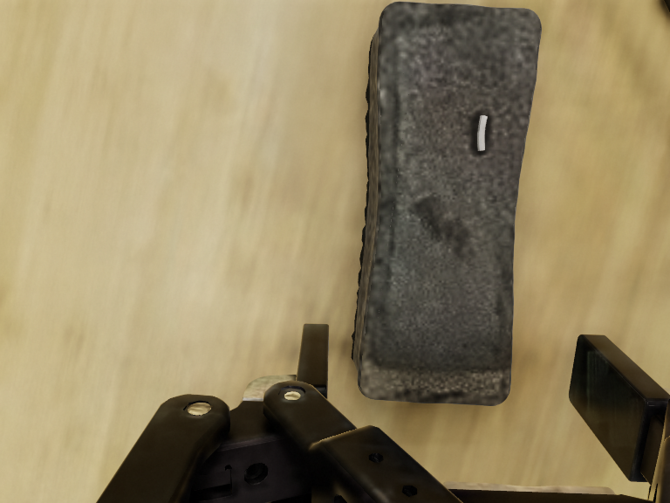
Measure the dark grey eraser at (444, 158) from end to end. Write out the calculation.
Real size ≈ 12.3 cm
Opposite edges: (424, 403), (458, 3)
Size in the image = sqrt((458 - 424)^2 + (403 - 3)^2) = 401 px
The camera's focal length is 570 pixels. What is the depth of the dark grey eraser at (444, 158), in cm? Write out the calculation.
Depth = focal length * real size / size in the image = 570 * 12.3 / 401 = 17.5 cm
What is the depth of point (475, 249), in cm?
17.7
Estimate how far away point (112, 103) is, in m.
0.203
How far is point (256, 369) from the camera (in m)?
0.214
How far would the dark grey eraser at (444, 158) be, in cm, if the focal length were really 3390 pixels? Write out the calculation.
Depth = focal length * real size / size in the image = 3390 * 12.3 / 401 = 104.0 cm
